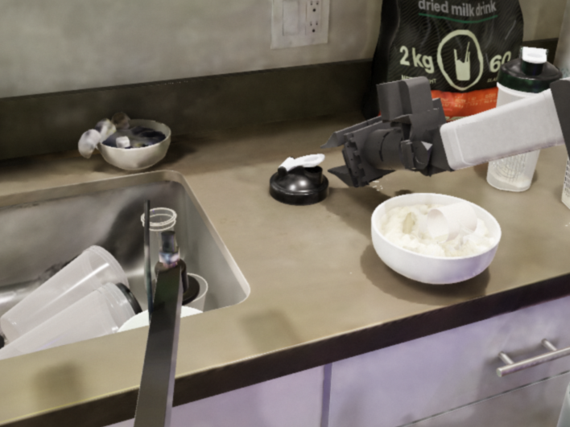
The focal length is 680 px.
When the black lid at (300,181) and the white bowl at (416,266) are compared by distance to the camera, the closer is the white bowl.
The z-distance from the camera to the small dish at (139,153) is 110.2 cm.
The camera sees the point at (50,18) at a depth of 110.7 cm.
